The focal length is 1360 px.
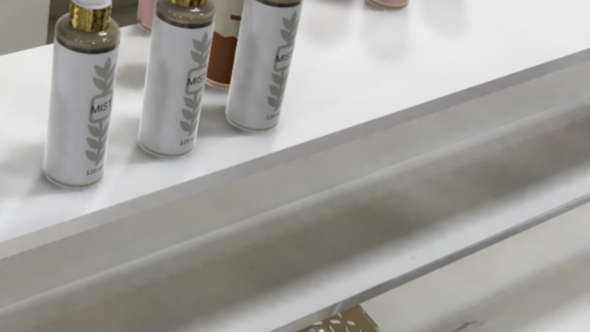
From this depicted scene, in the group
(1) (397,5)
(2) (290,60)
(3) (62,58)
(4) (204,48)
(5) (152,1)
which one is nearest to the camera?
(3) (62,58)

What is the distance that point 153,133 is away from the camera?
0.968 m

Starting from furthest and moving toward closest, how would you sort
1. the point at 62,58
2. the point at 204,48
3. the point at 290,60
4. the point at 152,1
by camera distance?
the point at 152,1
the point at 290,60
the point at 204,48
the point at 62,58

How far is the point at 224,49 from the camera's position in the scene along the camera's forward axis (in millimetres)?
1049

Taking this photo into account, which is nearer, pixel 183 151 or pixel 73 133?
pixel 73 133

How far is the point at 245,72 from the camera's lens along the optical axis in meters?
1.001

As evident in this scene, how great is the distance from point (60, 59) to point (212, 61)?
0.659ft

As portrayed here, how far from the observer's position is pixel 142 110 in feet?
3.188

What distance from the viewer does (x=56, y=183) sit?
929 mm

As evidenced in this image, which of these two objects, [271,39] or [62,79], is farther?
[271,39]

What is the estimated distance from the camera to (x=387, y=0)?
1226 millimetres

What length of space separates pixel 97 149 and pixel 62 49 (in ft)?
0.259

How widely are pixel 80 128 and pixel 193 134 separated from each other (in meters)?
0.105

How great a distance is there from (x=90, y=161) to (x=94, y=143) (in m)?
0.015

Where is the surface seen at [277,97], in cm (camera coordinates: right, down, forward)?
(-1.3, -5.1, 101.6)

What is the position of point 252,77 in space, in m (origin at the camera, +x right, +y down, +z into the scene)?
(-0.031, -0.065, 1.000)

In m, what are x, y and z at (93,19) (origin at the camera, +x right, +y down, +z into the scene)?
(-0.127, -0.093, 0.864)

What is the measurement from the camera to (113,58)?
2.895 ft

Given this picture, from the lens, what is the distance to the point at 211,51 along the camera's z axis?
1.055 metres

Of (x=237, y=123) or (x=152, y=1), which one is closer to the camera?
(x=237, y=123)

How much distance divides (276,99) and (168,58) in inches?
4.43

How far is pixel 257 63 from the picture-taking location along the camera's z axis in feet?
3.257

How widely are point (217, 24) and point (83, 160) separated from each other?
182mm
